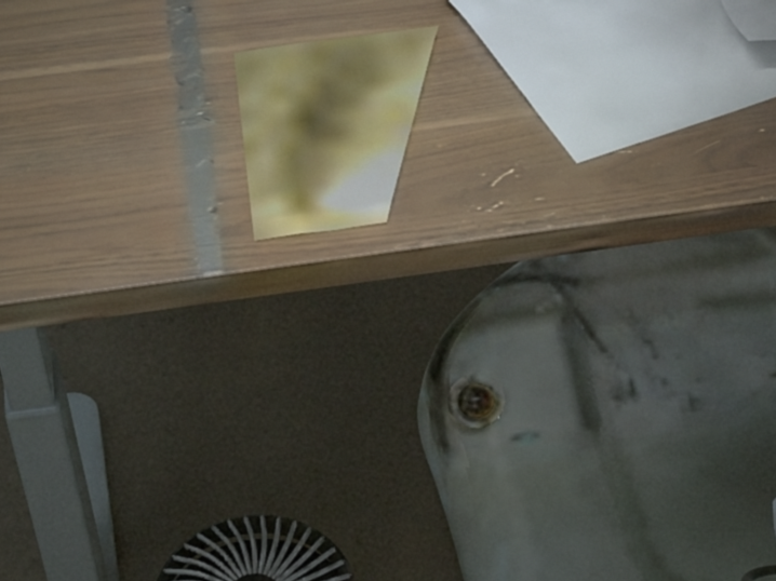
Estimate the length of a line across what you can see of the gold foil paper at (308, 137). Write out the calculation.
True span ≈ 11.1 cm
Endpoints: (244, 145), (411, 125)
Span in pixels = sqrt((411 - 244)^2 + (145 - 125)^2) = 168 px
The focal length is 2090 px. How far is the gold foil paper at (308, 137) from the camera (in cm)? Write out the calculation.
Distance from the camera = focal length * true span / span in pixels = 2090 * 11.1 / 168 = 138.1 cm
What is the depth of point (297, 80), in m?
1.408
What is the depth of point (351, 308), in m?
2.475
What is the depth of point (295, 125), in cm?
137.6
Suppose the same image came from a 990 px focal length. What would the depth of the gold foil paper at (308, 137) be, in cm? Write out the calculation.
Distance from the camera = focal length * true span / span in pixels = 990 * 11.1 / 168 = 65.4 cm
